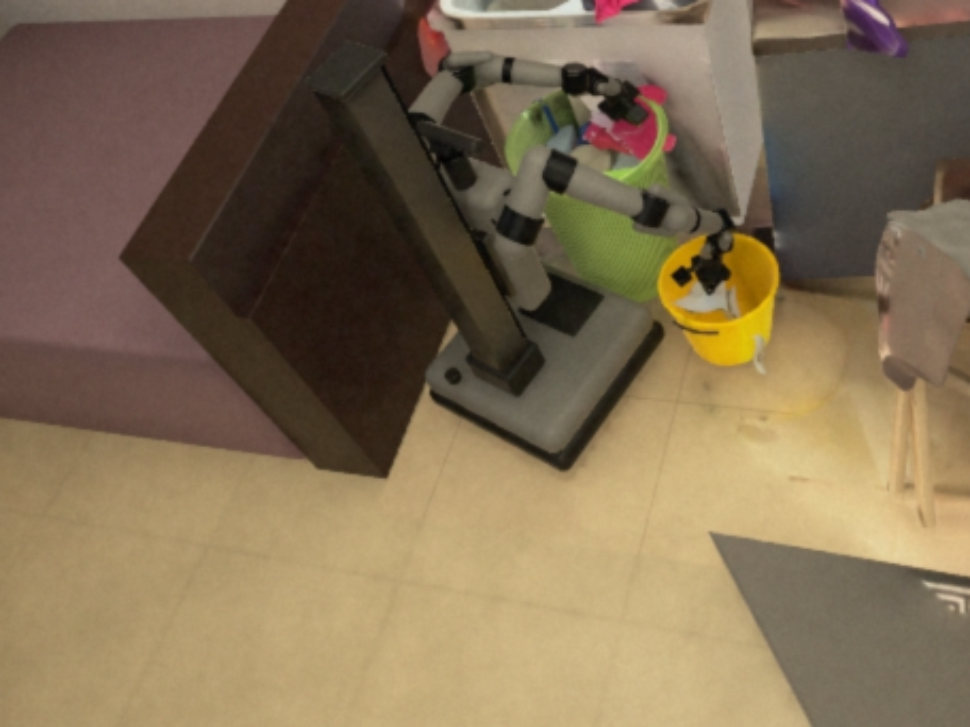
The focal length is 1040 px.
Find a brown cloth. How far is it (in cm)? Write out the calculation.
Location: (911, 294)
Endpoints: (927, 240), (927, 382)
Size in the image = 382 - 240 = 142 px
Physical size ~ 28.9 cm
Depth = focal length * physical size / size in the image = 1040 * 28.9 / 142 = 211.7 cm
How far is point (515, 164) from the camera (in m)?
2.645
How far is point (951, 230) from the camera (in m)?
2.137
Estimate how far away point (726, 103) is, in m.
2.801
